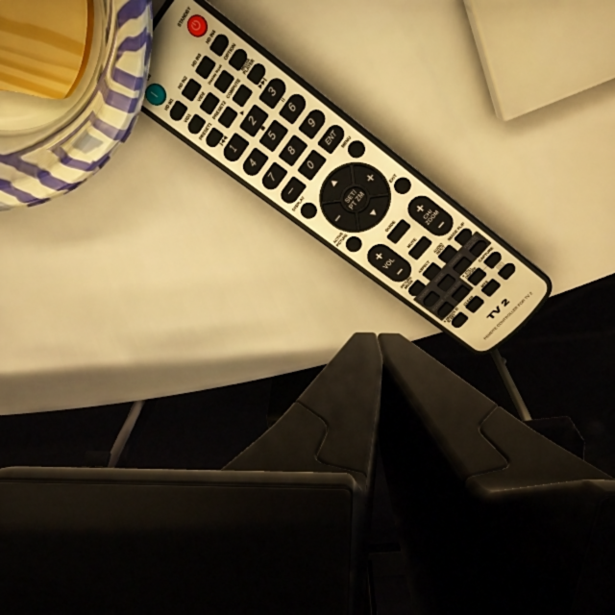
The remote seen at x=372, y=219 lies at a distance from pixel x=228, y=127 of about 2.8 in.
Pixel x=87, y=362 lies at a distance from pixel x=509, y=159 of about 9.3 in.
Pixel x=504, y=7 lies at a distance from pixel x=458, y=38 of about 0.9 in.
